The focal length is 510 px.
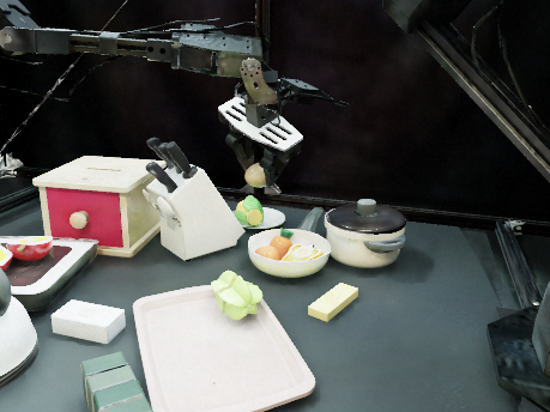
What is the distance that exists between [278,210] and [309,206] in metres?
0.06

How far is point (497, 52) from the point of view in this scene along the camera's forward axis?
2.635 ft

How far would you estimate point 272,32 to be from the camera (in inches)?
34.93

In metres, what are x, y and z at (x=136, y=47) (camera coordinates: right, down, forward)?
(-0.182, -0.208, 0.649)

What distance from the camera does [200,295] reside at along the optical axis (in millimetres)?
634

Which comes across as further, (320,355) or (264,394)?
(320,355)

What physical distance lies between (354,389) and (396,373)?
5.2 cm

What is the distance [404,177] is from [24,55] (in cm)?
81.0

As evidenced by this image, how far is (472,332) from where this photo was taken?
58.6 cm

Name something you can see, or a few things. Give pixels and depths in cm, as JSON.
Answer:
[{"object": "white block", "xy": [109, 326], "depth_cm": 54.7}, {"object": "knife block", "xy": [205, 207], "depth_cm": 72.5}, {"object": "green toy food", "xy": [246, 295], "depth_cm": 57.8}, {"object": "rectangular tray", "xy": [251, 371], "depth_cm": 50.8}, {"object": "black-handled utensil", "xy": [180, 155], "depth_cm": 67.9}, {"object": "cookware", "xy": [348, 216], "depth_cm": 73.5}]

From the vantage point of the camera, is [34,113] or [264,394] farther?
[34,113]

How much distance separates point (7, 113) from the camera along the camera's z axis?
109.4cm

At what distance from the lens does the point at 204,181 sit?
71.2 cm

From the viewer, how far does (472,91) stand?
476 millimetres

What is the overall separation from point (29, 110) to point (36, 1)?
0.23 meters

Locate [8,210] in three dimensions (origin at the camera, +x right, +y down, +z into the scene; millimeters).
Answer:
(-486, 7, 923)

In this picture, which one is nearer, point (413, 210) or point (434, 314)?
point (434, 314)

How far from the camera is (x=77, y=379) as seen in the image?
497mm
